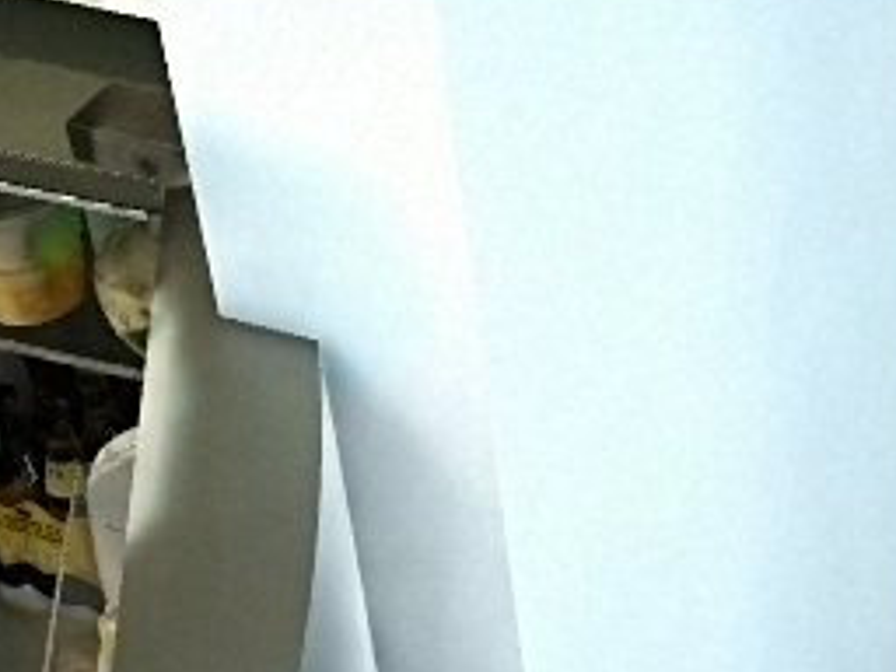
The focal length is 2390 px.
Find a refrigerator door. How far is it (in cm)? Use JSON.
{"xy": [225, 628], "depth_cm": 126.1}
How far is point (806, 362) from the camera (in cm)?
197.1
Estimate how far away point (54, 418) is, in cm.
211.9
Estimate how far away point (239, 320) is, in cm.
149.5
